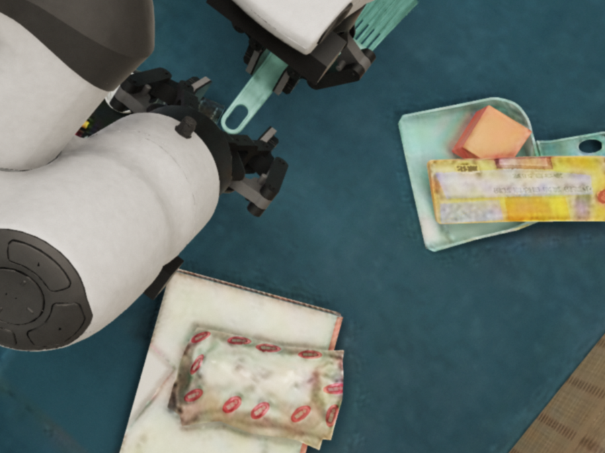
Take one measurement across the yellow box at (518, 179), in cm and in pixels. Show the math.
Physical size ≈ 6.2 cm
Opposite edges: (518, 157), (519, 221)
Apparent size = √((519 − 518)² + (221 − 157)²) = 64 px
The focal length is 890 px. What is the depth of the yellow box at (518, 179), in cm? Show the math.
Distance = focal length × physical size ÷ apparent size = 890 × 6.2 ÷ 64 = 86.2 cm
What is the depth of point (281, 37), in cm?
54.8
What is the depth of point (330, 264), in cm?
88.7
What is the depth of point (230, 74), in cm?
88.6
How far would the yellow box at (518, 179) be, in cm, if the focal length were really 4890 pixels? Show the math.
Distance = focal length × physical size ÷ apparent size = 4890 × 6.2 ÷ 64 = 473.7 cm
